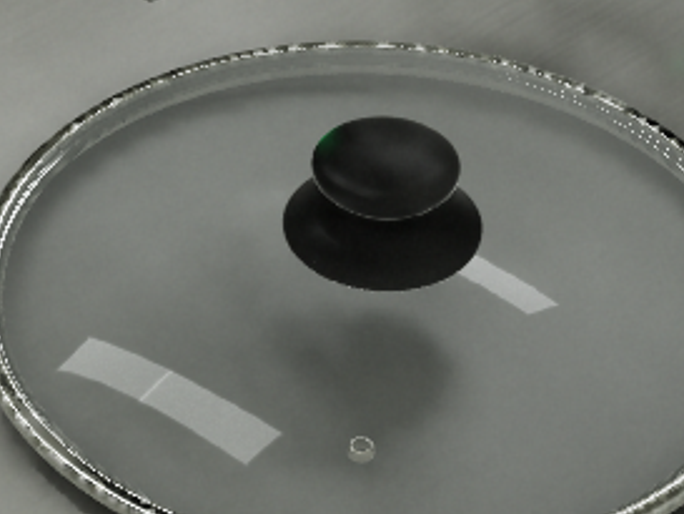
I'm checking: the spot at [86, 492] further than 60 in from the camera? Reply YES or NO. -> NO
what's the real distance the spot at [121, 101] to the spot at [86, 492] -> ~6.9 in
Between the spot at [91, 475] and the spot at [181, 46], what's closest to the camera? -> The closer one is the spot at [91, 475].
Is the camera more than 29 in away from the spot at [517, 63]? Reply YES or NO. -> YES
depth of the spot at [121, 101] -> Roughly 38.6 in.
Straight-line distance, the spot at [517, 63] to the spot at [181, 46]? -> Just about 4.4 in.
